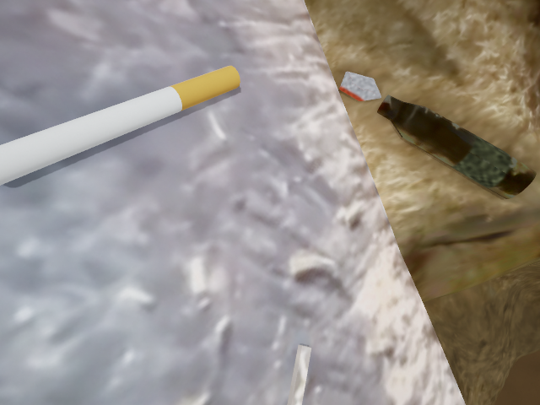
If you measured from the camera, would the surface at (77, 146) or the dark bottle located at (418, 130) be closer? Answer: The surface at (77, 146).
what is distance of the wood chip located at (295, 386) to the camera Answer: 92 millimeters.
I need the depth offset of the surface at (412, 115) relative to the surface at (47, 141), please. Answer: 412 millimeters.
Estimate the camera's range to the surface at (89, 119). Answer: 72 millimeters.
